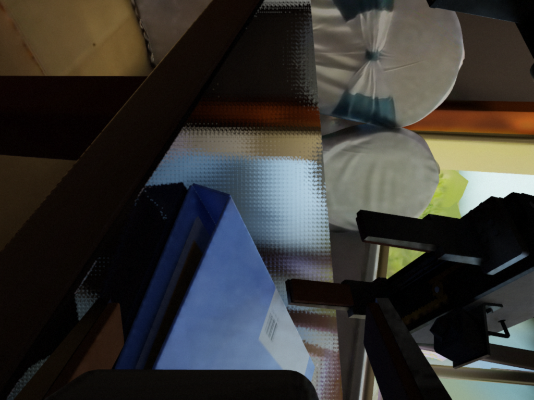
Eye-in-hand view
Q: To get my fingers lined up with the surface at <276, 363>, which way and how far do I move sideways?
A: Right: 14 mm
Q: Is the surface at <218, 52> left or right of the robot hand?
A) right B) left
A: B) left
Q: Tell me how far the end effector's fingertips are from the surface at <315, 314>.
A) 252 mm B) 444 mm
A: B) 444 mm
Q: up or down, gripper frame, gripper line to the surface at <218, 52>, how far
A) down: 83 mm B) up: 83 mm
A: B) up: 83 mm
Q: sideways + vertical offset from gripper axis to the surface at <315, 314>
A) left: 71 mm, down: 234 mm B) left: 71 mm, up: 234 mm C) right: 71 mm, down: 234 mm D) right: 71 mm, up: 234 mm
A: C) right: 71 mm, down: 234 mm
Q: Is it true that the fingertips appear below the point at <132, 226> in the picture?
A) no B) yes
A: B) yes
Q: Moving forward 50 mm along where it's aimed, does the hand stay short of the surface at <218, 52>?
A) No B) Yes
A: B) Yes
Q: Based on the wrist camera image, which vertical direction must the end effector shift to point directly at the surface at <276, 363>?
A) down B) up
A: A) down
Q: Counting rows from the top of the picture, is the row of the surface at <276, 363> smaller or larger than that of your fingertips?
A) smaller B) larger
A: B) larger
